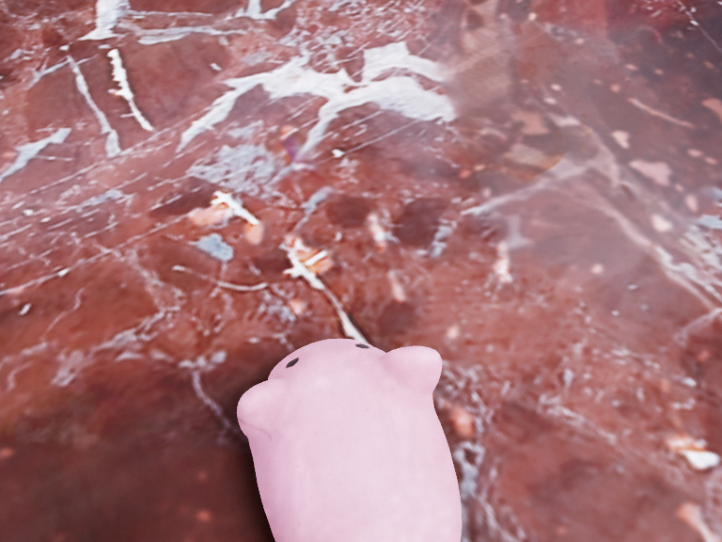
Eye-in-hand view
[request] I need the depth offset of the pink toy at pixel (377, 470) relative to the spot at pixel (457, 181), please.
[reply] -64 mm
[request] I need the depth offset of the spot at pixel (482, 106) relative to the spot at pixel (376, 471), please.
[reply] 78 mm
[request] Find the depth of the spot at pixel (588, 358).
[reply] 148 mm
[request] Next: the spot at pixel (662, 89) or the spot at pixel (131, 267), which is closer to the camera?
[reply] The spot at pixel (131, 267)
